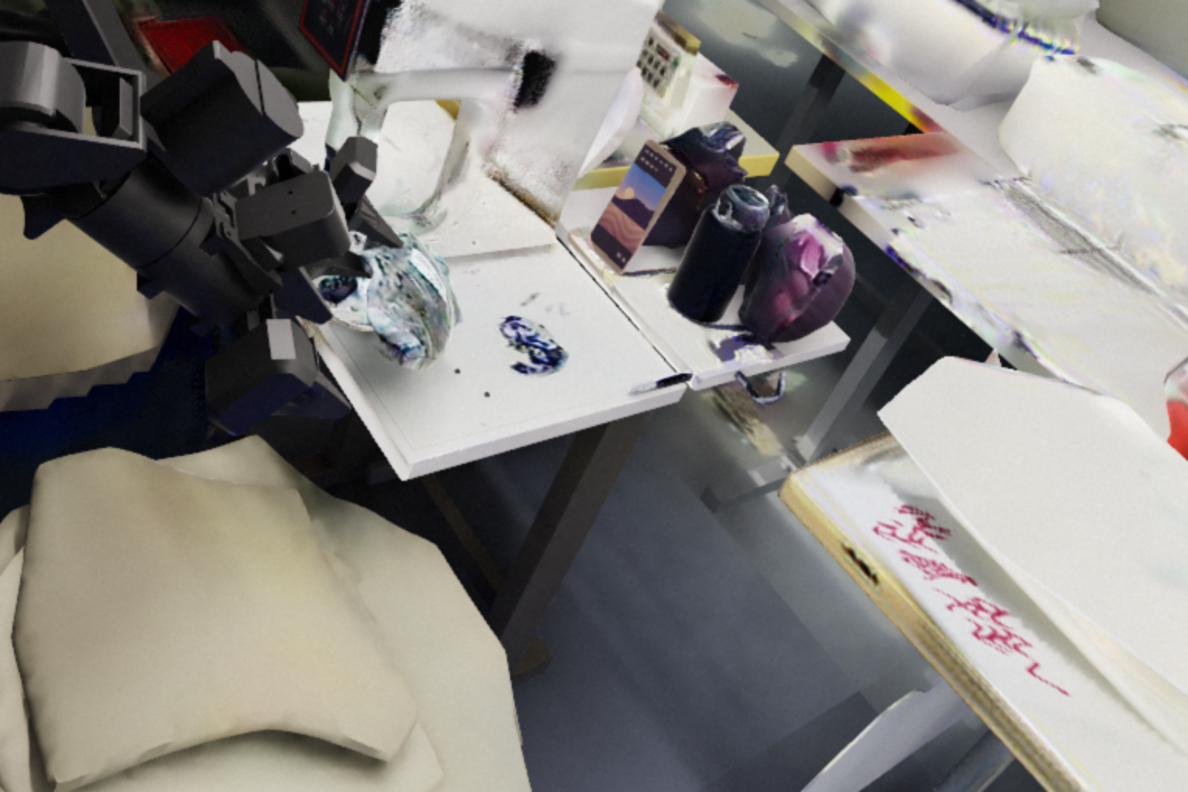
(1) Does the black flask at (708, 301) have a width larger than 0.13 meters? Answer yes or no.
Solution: no
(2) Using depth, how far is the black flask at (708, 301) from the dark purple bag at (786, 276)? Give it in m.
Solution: approximately 0.11 meters
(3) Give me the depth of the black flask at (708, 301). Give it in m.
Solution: approximately 1.45 meters
